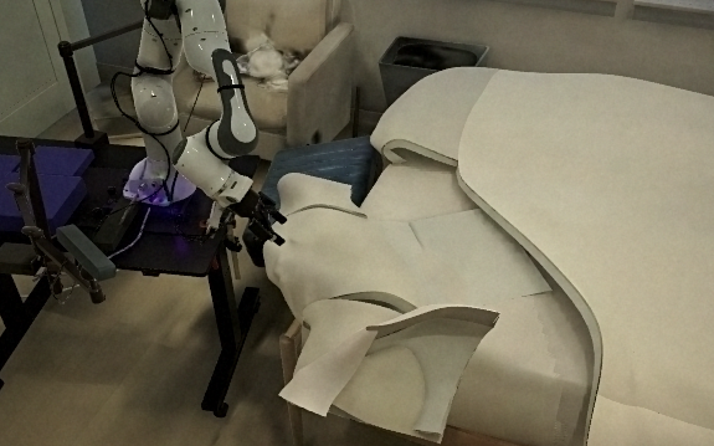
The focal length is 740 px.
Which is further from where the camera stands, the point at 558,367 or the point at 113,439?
the point at 113,439

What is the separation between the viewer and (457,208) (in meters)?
2.494

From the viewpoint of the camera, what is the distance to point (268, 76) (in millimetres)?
3550

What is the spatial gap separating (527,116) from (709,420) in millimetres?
1327

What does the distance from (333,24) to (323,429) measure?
195.5cm

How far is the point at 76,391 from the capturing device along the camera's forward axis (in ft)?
9.025

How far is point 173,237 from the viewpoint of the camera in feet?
7.395

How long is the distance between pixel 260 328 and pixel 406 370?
4.127 feet

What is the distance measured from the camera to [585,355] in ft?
6.508

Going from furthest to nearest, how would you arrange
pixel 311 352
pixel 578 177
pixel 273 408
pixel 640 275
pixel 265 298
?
1. pixel 265 298
2. pixel 273 408
3. pixel 578 177
4. pixel 640 275
5. pixel 311 352

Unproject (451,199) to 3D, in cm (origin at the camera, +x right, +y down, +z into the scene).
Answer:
(32.2, -8.0, 253.4)

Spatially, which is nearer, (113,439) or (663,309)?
(663,309)

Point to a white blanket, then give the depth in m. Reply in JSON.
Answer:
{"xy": [584, 184], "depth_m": 2.469}

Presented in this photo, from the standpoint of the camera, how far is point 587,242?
7.317ft

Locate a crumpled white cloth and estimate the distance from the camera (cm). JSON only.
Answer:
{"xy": [275, 78], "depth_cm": 350.2}

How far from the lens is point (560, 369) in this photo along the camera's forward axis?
194.9 centimetres

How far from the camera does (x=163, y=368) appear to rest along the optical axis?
2.830 meters

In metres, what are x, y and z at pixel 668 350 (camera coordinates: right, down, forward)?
(0.792, 0.325, 1.877)

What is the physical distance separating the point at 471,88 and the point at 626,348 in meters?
1.350
